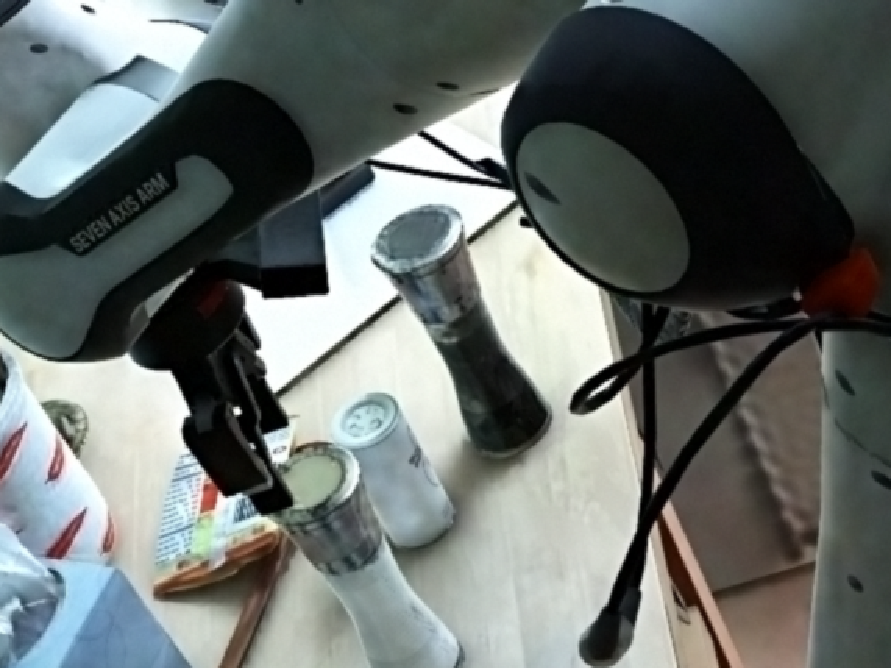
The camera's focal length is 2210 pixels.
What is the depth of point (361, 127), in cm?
86.5
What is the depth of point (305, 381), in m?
1.730
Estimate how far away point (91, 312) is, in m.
1.008
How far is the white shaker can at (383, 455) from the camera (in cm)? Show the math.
True size ≈ 12.0 cm
Endpoints: (353, 399), (432, 544)
Size in the image = √((432 − 353)² + (544 − 399)²) = 165 px
Distance = focal length × true size / size in the image = 2210 × 12.0 / 165 = 160.7 cm
